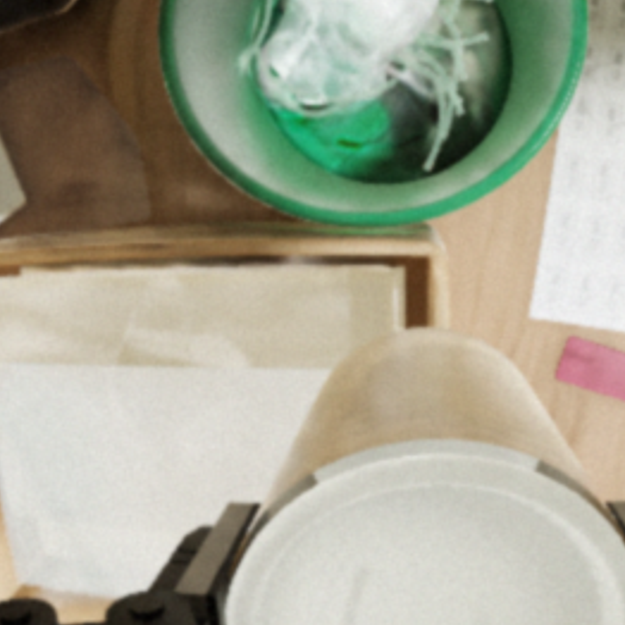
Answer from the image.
Which one is closer to the lens, the surface at [265, 132] or the surface at [483, 623], in this image?
=> surface at [483, 623]
Which one is closer to the lens, the surface at [454, 206] or the surface at [17, 619], in this image?
=> surface at [17, 619]
Which one is closer to the lens, the surface at [215, 542] or the surface at [597, 141], in this image?
=> surface at [215, 542]
